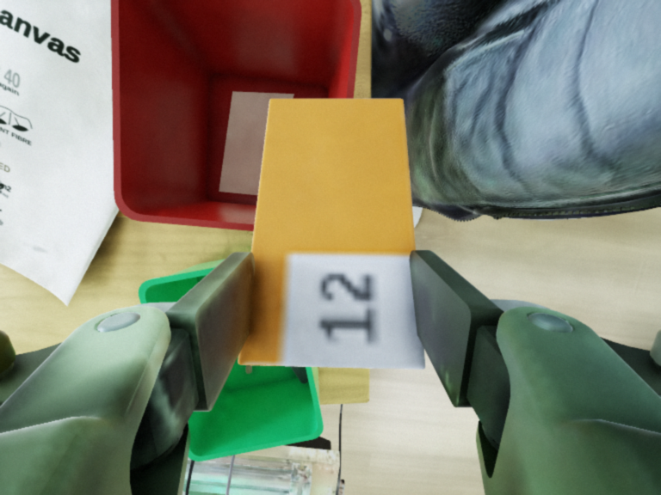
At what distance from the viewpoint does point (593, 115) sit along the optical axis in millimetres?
149

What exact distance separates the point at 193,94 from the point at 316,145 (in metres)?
0.17

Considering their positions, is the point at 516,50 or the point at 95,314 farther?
the point at 95,314

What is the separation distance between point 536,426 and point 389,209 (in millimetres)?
70

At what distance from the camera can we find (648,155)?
0.14m

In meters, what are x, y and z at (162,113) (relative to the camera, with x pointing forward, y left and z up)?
(0.181, 0.111, 0.088)

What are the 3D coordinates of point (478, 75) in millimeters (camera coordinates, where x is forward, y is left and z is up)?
(233, -125, 146)

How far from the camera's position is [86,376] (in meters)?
0.03

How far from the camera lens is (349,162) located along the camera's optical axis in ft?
0.32

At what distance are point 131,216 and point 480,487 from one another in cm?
198.3

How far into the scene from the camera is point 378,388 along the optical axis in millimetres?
1317

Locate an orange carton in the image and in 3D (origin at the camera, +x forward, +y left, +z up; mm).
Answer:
(339, 203), at (91, -3, 15)

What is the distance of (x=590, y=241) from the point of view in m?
1.25

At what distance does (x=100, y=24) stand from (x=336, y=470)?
27.81 inches

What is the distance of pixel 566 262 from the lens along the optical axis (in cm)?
126.0

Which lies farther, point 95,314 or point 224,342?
point 95,314

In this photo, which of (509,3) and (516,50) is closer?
(516,50)

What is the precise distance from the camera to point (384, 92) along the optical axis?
16.69 inches
